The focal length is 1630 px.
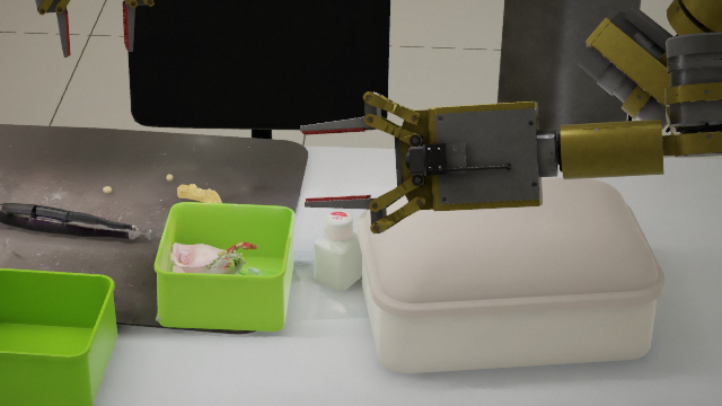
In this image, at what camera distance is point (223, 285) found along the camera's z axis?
1.62 metres

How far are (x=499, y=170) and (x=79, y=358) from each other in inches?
16.68

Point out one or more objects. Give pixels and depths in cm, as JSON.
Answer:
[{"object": "beige container", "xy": [609, 324], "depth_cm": 159.2}, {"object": "black dental handpiece", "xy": [29, 221], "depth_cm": 178.7}, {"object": "white bottle", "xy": [333, 274], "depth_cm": 171.0}, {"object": "yellow denture arch", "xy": [195, 193], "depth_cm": 186.0}]

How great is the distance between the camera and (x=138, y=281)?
5.652 ft

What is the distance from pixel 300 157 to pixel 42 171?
30.4 cm

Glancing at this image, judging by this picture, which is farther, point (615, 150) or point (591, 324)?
point (591, 324)

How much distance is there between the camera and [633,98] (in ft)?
5.53

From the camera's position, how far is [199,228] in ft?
5.72

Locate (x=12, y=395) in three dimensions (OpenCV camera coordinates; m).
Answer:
(-0.326, 0.180, 1.532)

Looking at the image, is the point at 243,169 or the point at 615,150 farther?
the point at 243,169

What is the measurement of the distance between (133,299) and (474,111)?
0.47 metres

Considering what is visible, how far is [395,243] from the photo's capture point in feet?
5.20

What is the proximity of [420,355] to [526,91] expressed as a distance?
52.8 centimetres

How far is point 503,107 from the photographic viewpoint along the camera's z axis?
4.661ft

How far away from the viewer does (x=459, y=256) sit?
155.8 centimetres

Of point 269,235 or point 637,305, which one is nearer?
point 637,305

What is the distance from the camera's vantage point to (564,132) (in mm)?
1415

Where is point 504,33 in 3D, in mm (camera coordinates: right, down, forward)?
(177, -208, 2006)
